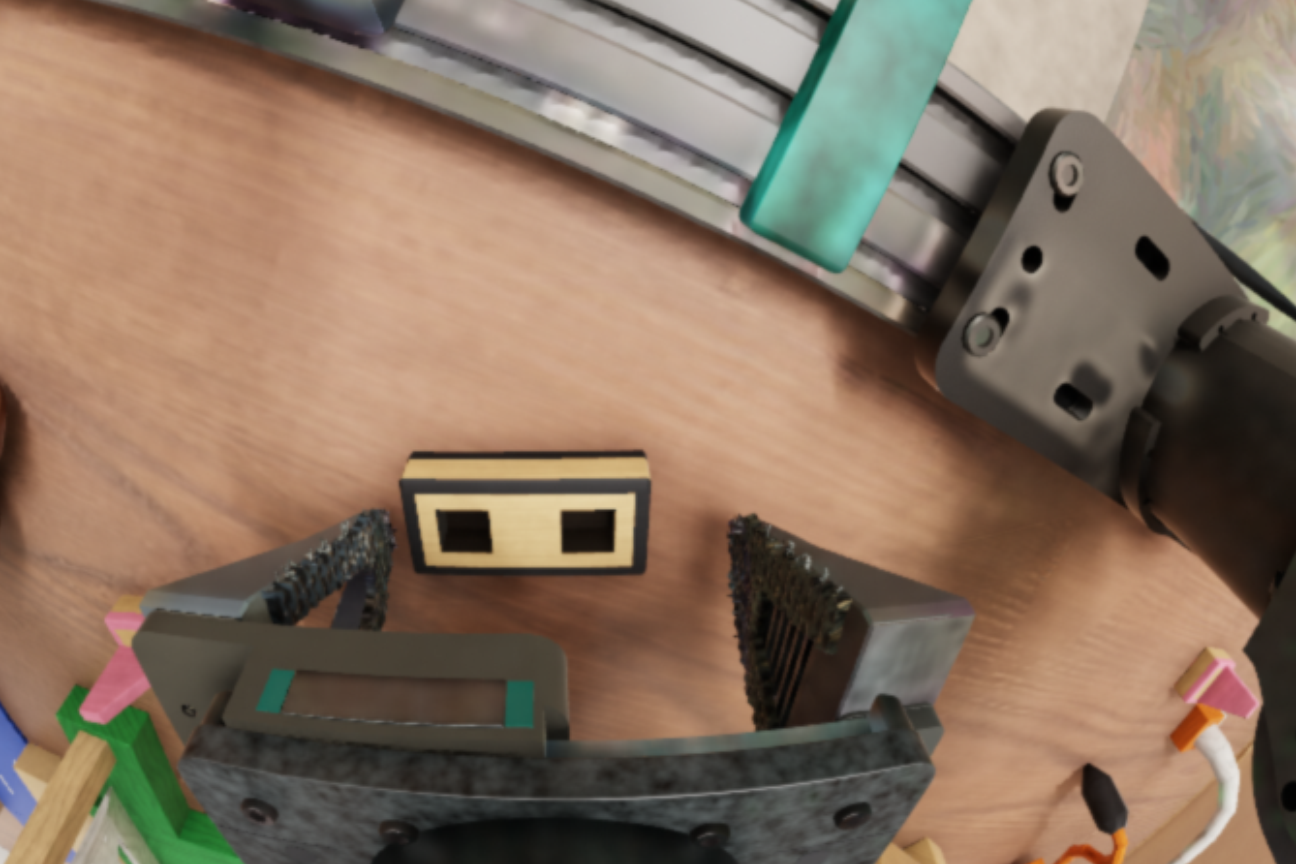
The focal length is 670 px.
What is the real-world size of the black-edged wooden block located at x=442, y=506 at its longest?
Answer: about 63 millimeters
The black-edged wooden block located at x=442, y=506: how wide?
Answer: about 34 millimeters
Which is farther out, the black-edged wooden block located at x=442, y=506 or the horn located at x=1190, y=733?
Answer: the horn
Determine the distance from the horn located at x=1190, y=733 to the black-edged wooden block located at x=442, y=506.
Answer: about 487 millimeters
